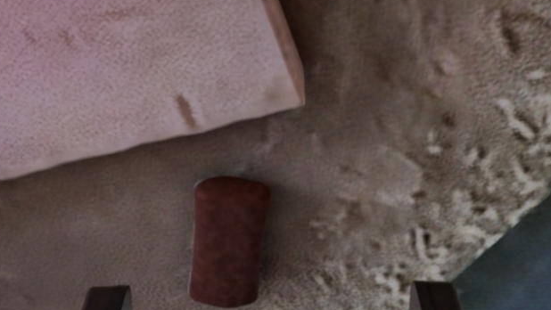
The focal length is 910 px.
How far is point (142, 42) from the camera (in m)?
0.196
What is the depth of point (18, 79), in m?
0.202
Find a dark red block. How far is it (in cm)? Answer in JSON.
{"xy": [228, 216], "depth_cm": 23.2}
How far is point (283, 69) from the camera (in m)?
0.200
